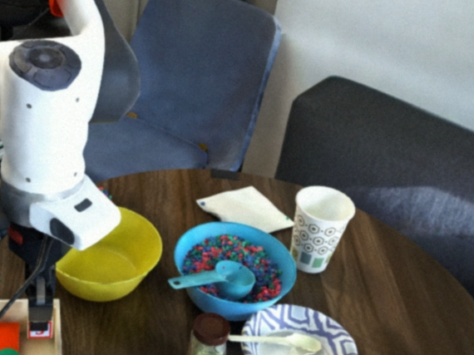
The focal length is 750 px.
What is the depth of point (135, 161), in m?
2.538
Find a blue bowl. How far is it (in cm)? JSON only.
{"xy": [238, 314], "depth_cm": 104.0}
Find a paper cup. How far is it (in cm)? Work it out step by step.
Location: (313, 240)
Endpoints: (318, 272), (327, 187)
Span in the image = √((327 - 318)² + (272 - 187)²) = 85 px
Real span ≈ 13.3 cm
Distance from the camera = focal length · real span / span in the image = 750 · 13.3 / 85 = 117.4 cm
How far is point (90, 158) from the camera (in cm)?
253.0
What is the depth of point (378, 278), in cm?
117.6
